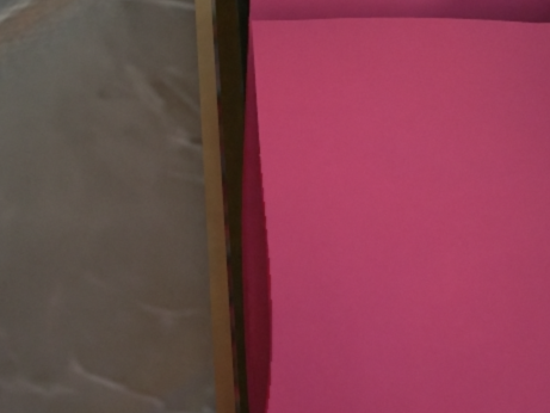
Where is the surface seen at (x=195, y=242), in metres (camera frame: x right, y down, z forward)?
(-0.019, 0.009, 0.193)

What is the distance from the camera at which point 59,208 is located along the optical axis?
197 mm

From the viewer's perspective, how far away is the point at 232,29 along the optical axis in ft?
0.68

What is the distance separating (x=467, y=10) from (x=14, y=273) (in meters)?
0.12

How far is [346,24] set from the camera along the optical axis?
0.423ft

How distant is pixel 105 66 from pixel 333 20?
0.324 feet

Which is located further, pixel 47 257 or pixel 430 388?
pixel 47 257

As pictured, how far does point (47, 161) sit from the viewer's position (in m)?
0.20

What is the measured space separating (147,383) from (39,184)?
0.187 ft

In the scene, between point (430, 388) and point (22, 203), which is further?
point (22, 203)

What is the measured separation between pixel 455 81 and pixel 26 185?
0.381ft

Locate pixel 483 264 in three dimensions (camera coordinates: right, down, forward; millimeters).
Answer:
(30, 8, 117)

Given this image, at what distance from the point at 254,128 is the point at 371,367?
5.3 centimetres

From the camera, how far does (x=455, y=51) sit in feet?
0.42

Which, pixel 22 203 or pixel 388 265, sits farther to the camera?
pixel 22 203

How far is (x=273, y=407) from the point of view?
11.2 cm

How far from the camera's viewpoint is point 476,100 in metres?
0.12

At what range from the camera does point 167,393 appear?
0.590 feet

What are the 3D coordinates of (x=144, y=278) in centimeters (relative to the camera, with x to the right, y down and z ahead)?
(-3.1, 1.7, 19.0)

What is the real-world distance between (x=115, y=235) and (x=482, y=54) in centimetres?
10.2

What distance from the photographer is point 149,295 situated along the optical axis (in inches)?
7.41
